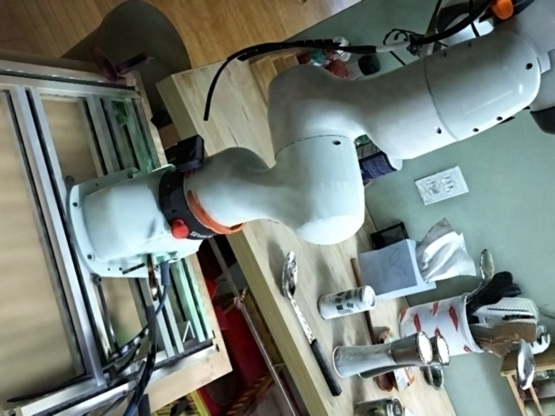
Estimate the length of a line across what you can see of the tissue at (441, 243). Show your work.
Actual size ≈ 12.8 cm
Edges: (437, 222), (448, 278)
Size in the image = sqrt((448 - 437)^2 + (278 - 222)^2) = 57 px
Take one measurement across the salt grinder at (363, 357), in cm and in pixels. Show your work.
Actual size ≈ 5.0 cm
Edges: (361, 346), (366, 371)
Size in the image = sqrt((366 - 361)^2 + (371 - 346)^2) = 25 px
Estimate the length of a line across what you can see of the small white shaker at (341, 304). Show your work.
Actual size ≈ 4.7 cm
Edges: (339, 292), (344, 315)
Size in the image = sqrt((344 - 339)^2 + (315 - 292)^2) = 24 px
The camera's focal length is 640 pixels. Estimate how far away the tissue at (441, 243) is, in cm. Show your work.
Distance from the camera = focal length * actual size / size in the image = 640 * 12.8 / 57 = 143.7 cm
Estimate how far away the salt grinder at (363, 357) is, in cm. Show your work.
Distance from the camera = focal length * actual size / size in the image = 640 * 5.0 / 25 = 128.0 cm
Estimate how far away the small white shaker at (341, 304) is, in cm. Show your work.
Distance from the camera = focal length * actual size / size in the image = 640 * 4.7 / 24 = 125.3 cm
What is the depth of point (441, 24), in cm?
113.4
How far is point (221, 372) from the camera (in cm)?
114.1
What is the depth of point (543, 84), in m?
0.747
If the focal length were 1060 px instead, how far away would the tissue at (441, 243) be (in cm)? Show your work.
Distance from the camera = focal length * actual size / size in the image = 1060 * 12.8 / 57 = 238.0 cm
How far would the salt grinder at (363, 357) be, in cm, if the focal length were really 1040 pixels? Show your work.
Distance from the camera = focal length * actual size / size in the image = 1040 * 5.0 / 25 = 208.0 cm
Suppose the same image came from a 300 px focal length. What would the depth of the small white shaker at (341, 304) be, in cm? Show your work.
Distance from the camera = focal length * actual size / size in the image = 300 * 4.7 / 24 = 58.8 cm
